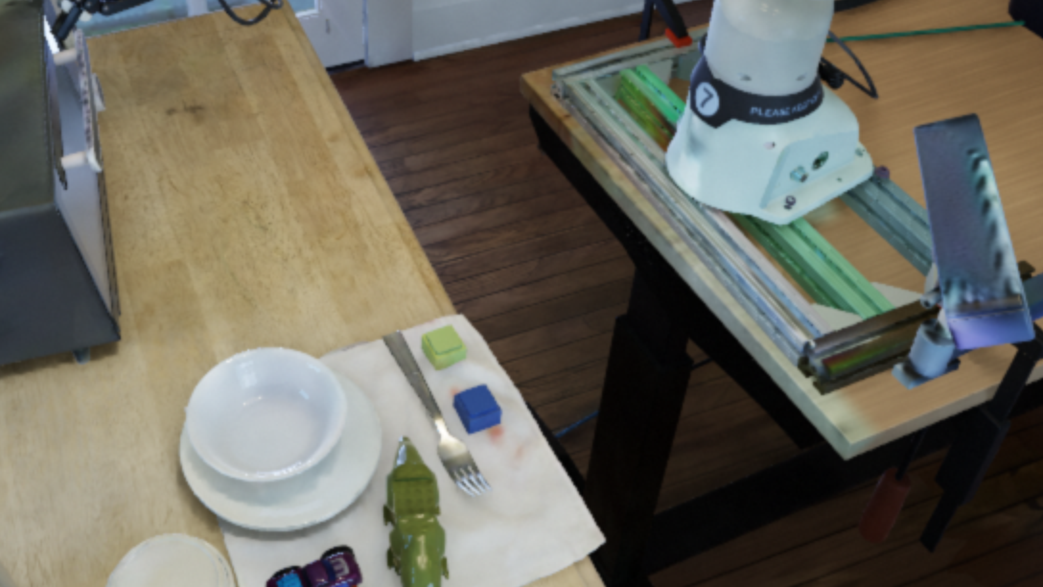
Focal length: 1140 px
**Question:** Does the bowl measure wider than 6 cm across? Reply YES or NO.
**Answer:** YES.

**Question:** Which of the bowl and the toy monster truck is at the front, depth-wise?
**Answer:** That's the toy monster truck.

